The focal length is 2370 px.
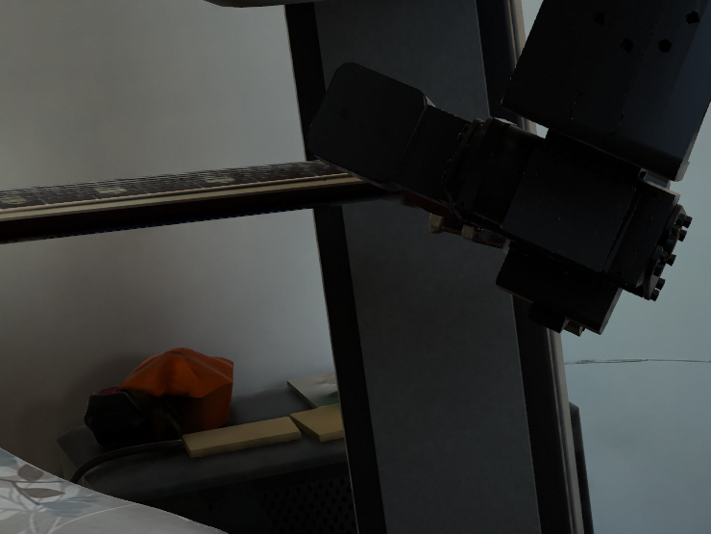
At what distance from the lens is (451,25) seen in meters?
1.512

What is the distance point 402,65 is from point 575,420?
733mm

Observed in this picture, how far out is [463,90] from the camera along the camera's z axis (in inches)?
59.86

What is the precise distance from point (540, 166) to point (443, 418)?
598mm

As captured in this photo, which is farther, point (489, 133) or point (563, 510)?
point (563, 510)

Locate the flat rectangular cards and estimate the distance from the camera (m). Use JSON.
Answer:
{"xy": [318, 425], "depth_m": 2.193}

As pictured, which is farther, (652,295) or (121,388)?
(121,388)

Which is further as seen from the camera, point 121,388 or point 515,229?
point 121,388

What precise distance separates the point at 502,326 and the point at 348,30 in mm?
218

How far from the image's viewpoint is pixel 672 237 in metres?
1.002

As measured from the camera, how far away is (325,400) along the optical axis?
2286mm

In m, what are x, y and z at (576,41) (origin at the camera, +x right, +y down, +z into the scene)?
(0.087, -0.089, 0.938)

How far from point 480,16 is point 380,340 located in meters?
0.223

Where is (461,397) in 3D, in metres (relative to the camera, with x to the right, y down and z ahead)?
(0.070, 0.086, 1.568)

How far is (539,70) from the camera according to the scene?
3.094ft

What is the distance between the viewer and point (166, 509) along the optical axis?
6.841ft

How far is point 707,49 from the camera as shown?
0.930m

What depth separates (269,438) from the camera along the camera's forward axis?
2.180 meters
